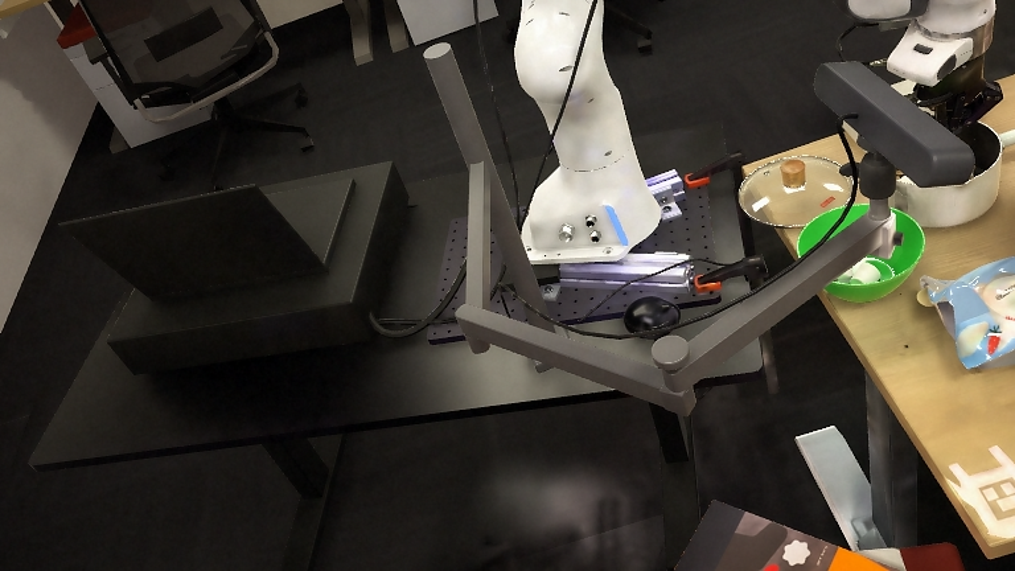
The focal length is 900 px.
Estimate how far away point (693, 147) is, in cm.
159.9
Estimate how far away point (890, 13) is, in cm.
104.9
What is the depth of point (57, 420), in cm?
155.7
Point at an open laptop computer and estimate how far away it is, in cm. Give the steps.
Pixel: (143, 254)
Opposite edges: (101, 260), (344, 219)
Size in pixels = √((344 - 101)² + (260 - 219)²) = 246 px
True size ≈ 39.5 cm
Depth = focal length × true size / size in pixels = 900 × 39.5 / 246 = 144.5 cm
